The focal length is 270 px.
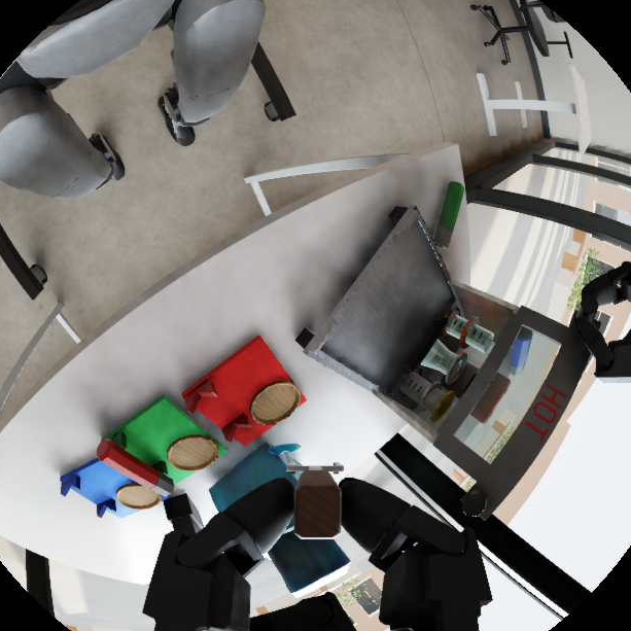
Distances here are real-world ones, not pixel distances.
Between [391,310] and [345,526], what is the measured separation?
0.621 feet

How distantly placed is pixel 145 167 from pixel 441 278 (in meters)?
0.84

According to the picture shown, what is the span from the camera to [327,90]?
0.80 metres

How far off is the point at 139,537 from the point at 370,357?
38.1 centimetres

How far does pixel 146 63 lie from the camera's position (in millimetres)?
454

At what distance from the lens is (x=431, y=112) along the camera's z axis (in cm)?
108.2

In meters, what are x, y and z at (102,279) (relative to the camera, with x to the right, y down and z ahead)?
(-0.678, -0.118, 0.671)

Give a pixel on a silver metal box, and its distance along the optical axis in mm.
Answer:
[396,293], 236 mm

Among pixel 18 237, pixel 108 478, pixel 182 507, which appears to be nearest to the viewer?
pixel 108 478

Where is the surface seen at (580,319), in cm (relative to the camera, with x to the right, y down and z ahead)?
(20.8, 0.2, 14.1)

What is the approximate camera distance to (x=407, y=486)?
41.9 centimetres

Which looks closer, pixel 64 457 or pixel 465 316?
pixel 64 457

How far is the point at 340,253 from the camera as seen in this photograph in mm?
217

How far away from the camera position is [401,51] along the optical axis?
843 millimetres

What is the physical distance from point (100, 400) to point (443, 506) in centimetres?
46.1

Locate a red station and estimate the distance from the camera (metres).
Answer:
(273, 396), 0.229 metres

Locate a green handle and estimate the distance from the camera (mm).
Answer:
[440,236], 259 mm

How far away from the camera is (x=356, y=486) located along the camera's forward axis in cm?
9.1

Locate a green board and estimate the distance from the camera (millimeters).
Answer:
[153, 434], 178 millimeters

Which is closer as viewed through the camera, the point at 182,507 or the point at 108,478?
the point at 108,478

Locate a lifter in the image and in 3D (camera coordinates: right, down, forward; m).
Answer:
[321,525], at (0.003, 0.073, 0.075)

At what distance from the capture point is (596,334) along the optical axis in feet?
0.40
